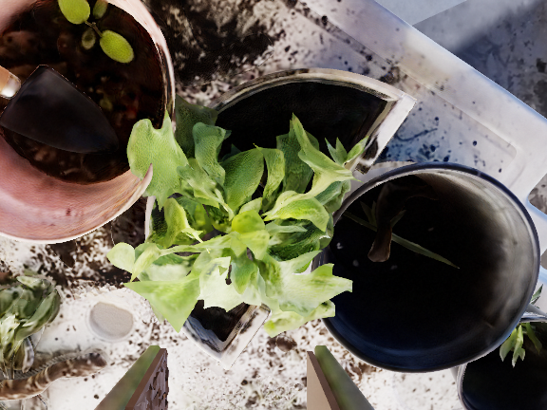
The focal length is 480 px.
Q: Give the depth of the green leafy plant located at <273, 241> relative to the camera. (Unit: meters) No need to be exact.
A: 0.29 m from the camera.
Q: When you look at this photo, can you tell me which of the two, the white planter located at <373, 118> or pixel <168, 63>, is positioned farther away from the camera that took it?
A: The white planter located at <373, 118>, I'd say.
Q: Can you tell how much farther the camera is from pixel <123, 71> than from pixel <356, 404>, in meters? No need to be exact.
A: Roughly 0.20 m farther from the camera.
Q: Estimate the camera's range to the wooden handled trowel located at <47, 119>. (Unit: meters) No need to be exact.
A: Roughly 0.30 m.
Q: Can you tell how far pixel <374, 353> is from the camera, in meters? No need to be exact.
A: Depth: 0.34 m.
Q: please estimate depth for pixel <459, 209>
(Unit: meters) No need to be exact.
A: Its depth is about 0.38 m.
Q: Tell me the distance from the viewpoint to pixel <330, 142>. (Unit: meters) No need to be exact.
A: I'd say 0.30 m.
